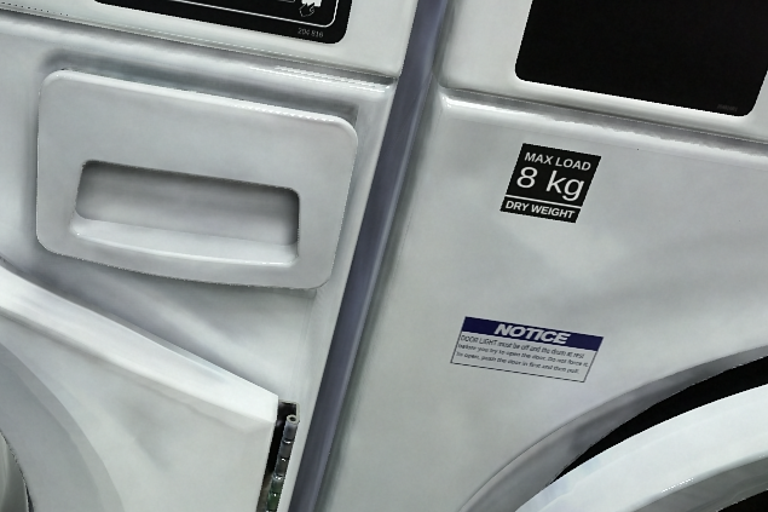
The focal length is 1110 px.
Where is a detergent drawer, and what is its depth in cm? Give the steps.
Position in the image: (188, 207)
Edges: (37, 159), (343, 212)
Apparent size = √((343 − 37)² + (212 − 159)²) = 311 px
Actual size ≈ 13.8 cm
Depth = focal length × actual size / apparent size = 1110 × 13.8 / 311 = 49.3 cm
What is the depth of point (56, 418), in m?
0.555
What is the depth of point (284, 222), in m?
0.518
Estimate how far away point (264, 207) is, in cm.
51.4
